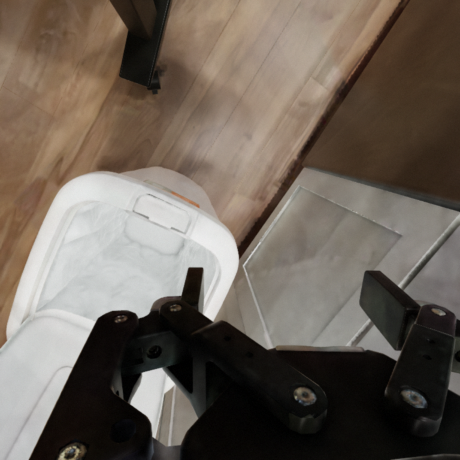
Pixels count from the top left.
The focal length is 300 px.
The Euclidean distance from the gripper fingertips to the point at column 77, row 194 is 38.1 cm.
According to the wrist camera, the point at column 310, row 329 sits relative to the claw's center line at 24.6 cm down.
Centering the tool tip on the point at column 435, row 244 calls for a sideways translation of 24.1 cm right.
The approach-axis offset between the TCP and the point at column 310, row 329 is 28.7 cm.
Moving straight along its axis, the tool tip reaches the level of the point at column 435, row 244 after 20.4 cm.
The arm's lateral step to align the jaws with the point at column 310, row 329 is 11.7 cm right.
